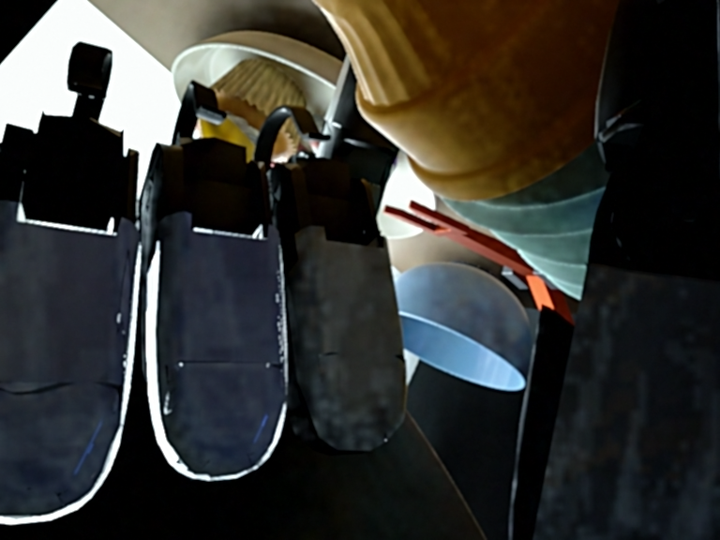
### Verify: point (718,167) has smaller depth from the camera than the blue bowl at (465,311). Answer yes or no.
Yes.

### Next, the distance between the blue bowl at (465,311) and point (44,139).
About 0.37 m.

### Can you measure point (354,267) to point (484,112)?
About 0.03 m.

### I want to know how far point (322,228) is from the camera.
About 0.08 m.

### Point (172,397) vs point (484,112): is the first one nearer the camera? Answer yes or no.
Yes.

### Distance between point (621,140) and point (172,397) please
About 0.07 m.

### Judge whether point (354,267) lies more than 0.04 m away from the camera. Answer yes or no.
Yes.

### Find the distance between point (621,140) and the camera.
About 0.08 m.

